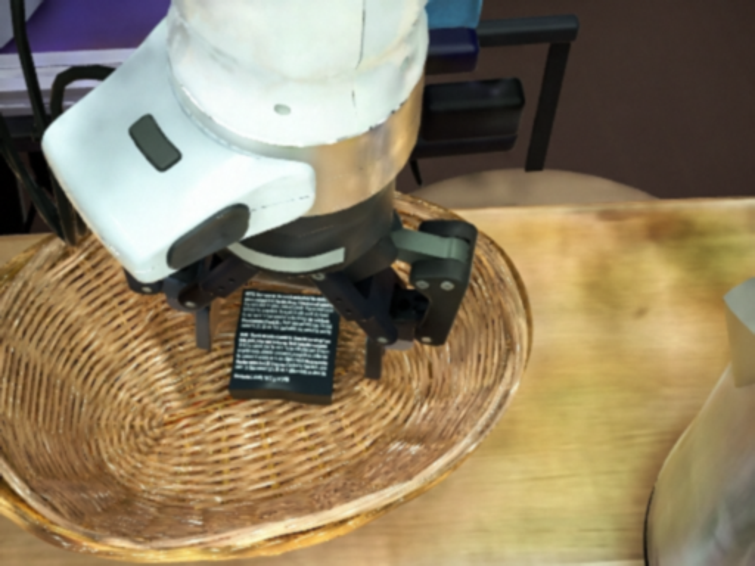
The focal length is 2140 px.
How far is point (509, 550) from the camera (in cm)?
91.7
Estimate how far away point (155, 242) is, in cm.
70.1
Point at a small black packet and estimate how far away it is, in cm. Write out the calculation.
Pixel: (264, 355)
Edge pixels: (279, 399), (290, 293)
Apparent span = sqrt((290 - 279)**2 + (399 - 293)**2) = 107 px
True span ~ 4.7 cm
Distance from the camera = focal length * true span / apparent span = 2140 * 4.7 / 107 = 94.0 cm
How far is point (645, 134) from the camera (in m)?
2.190
